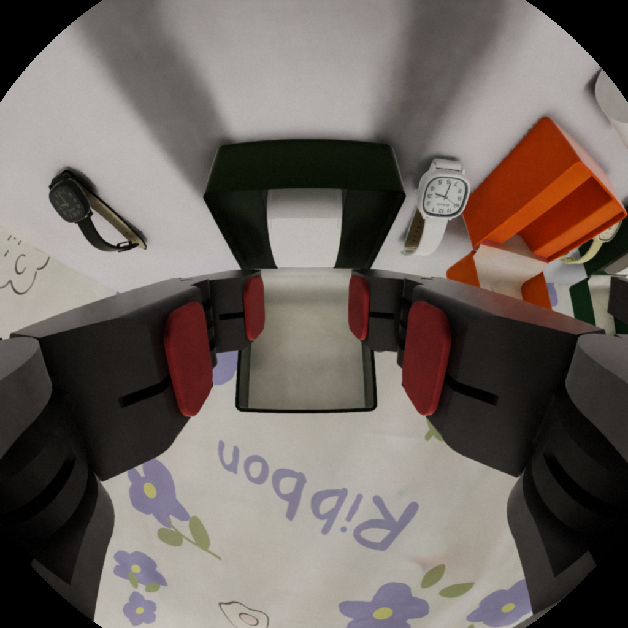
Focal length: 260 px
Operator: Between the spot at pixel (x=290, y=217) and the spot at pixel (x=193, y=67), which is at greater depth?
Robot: spot at pixel (x=290, y=217)
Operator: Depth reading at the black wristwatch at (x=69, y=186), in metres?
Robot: 0.101
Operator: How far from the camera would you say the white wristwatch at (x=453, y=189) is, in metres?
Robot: 0.130
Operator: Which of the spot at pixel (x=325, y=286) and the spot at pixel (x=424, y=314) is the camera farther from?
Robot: spot at pixel (x=325, y=286)
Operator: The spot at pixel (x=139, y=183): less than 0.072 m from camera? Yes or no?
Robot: no
